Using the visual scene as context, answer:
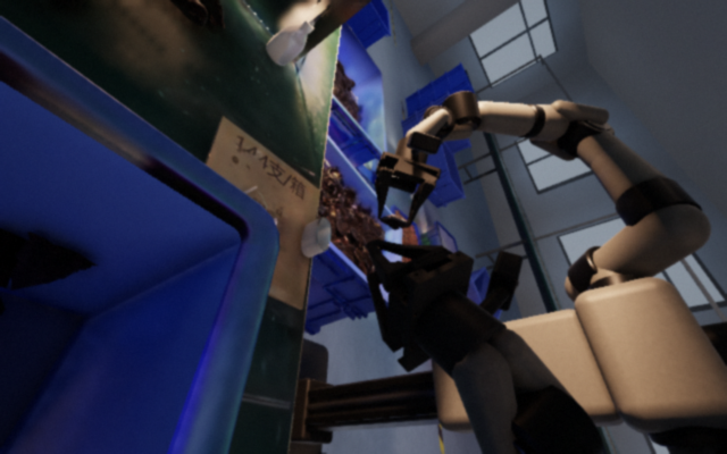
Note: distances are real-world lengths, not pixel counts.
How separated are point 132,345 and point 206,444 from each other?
0.07 meters

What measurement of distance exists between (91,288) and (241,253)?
0.11 metres

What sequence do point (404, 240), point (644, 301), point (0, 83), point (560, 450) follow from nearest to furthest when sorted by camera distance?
point (0, 83) → point (560, 450) → point (644, 301) → point (404, 240)

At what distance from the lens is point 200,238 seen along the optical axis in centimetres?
14.2

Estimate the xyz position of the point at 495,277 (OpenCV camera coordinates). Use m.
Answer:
(0.121, 0.046, 0.290)

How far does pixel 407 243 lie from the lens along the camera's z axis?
97.54 inches

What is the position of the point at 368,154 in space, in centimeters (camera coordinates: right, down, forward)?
(1.9, -26.7, 117.9)

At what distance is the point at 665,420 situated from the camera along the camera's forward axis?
400mm

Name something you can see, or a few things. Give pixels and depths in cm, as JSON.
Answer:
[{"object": "white squeeze bottle", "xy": [289, 38], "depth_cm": 47.0}]

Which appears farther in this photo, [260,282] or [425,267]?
[425,267]

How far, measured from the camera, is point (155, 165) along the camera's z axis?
11.5 cm

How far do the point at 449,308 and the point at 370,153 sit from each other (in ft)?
3.25

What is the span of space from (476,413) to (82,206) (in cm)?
23.9

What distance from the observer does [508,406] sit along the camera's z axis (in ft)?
0.67

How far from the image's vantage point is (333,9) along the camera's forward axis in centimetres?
48.5

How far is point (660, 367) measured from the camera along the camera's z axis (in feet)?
1.38

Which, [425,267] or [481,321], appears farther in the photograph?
[425,267]

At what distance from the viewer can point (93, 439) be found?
0.12 meters
